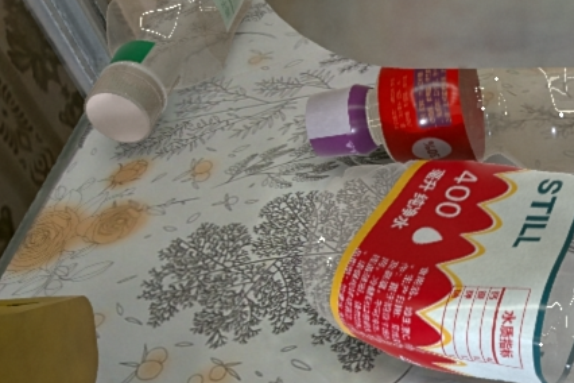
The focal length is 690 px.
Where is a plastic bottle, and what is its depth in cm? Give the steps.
Location: (481, 258)
Endpoints: (519, 382), (560, 172)
Span in the image = √((560 − 519)² + (382 − 172)²) = 214 px
Physical span ≈ 7.1 cm
Distance = focal length × physical span / span in the image = 690 × 7.1 / 214 = 22.9 cm
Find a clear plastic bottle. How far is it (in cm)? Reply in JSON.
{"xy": [183, 35], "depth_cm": 38.5}
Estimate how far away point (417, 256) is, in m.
0.22
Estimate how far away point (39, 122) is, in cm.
49.7
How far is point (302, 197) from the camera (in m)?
0.32
